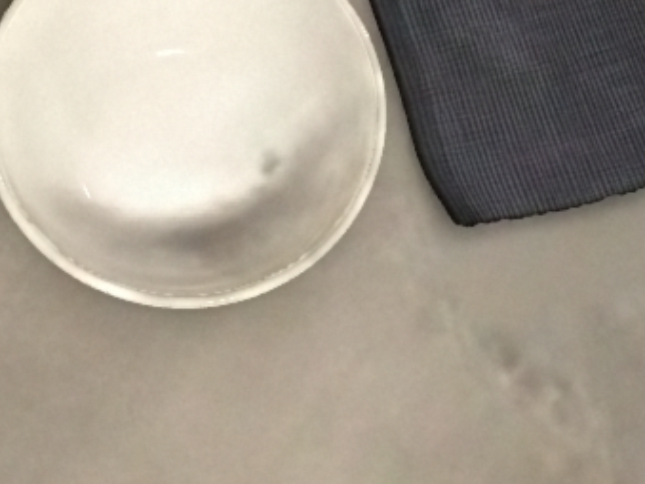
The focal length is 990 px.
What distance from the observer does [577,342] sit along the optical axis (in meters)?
0.470

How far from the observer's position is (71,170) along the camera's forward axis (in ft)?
1.400

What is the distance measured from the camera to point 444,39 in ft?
1.556

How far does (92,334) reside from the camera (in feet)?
1.413

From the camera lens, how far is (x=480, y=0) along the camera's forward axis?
0.481 meters

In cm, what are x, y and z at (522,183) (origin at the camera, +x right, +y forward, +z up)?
(9.4, 47.1, 2.8)

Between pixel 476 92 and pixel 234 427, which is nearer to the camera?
pixel 234 427

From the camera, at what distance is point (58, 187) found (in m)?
0.419

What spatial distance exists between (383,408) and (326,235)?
0.109m

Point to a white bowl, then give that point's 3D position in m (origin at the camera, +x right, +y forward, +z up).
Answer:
[202,98], at (-0.054, 0.446, 0.065)

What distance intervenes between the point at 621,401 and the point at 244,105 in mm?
220

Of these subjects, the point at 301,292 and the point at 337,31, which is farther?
the point at 301,292

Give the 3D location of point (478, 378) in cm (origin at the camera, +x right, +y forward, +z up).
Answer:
(7.0, 45.9, -6.1)

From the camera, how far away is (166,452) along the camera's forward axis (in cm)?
43.0

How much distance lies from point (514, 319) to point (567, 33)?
14.3 cm

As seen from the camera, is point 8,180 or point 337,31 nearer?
point 8,180

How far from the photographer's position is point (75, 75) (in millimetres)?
426

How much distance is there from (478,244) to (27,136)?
209 mm
